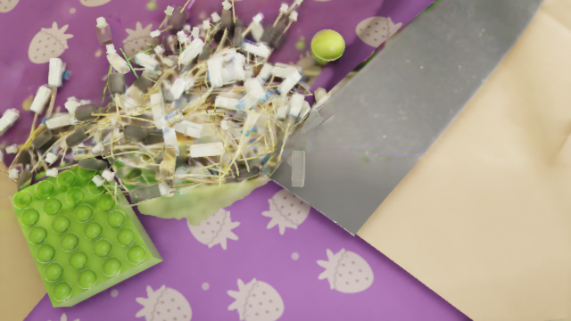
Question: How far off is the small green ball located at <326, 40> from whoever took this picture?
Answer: It's 43.7cm away.

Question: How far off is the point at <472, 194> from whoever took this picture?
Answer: It's 41.9cm away.

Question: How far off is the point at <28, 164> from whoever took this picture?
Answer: It's 44.1cm away.

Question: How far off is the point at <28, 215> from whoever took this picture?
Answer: It's 38.6cm away.

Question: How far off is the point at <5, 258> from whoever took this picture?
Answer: It's 41.7cm away.

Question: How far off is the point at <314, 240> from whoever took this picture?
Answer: It's 42.1cm away.

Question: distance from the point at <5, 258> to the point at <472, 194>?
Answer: That's roughly 40.7cm.

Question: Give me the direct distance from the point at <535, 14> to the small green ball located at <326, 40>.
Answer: About 20.7cm apart.

